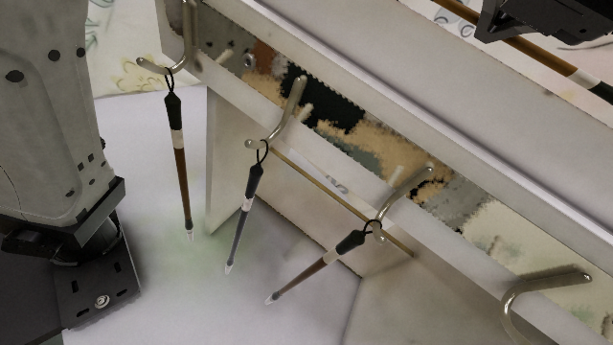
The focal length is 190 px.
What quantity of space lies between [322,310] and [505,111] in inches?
15.29

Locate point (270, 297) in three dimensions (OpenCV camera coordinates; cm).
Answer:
(-4.9, 17.0, 26.4)

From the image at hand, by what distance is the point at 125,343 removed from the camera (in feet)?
0.807

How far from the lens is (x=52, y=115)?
0.109 meters

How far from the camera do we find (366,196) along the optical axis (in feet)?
0.403

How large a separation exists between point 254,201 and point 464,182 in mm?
400

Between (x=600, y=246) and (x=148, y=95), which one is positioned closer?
(x=600, y=246)

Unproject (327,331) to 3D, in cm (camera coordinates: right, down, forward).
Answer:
(3.5, 27.2, 33.3)

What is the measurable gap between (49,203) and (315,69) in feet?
0.736

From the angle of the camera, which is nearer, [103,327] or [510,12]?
[510,12]

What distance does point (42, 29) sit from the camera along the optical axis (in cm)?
8.5

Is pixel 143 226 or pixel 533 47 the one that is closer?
pixel 533 47

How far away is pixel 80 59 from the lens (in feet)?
0.364

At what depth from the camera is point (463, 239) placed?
4.18 inches

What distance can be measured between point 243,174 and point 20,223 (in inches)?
8.26

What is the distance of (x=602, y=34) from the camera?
9.6 cm

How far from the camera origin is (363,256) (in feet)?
1.218

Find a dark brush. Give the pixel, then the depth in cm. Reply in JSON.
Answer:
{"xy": [246, 206], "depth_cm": 15.8}
